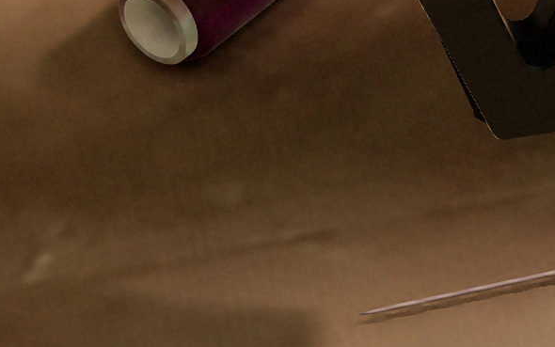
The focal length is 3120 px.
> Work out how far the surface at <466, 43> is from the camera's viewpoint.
46.2 cm
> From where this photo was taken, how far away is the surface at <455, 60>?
46.4 cm
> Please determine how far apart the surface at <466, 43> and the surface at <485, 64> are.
0.6 cm
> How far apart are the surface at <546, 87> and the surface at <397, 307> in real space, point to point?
5.2 cm
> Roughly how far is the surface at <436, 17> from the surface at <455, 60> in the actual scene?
1.0 cm
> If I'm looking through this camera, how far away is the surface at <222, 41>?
55.7 cm
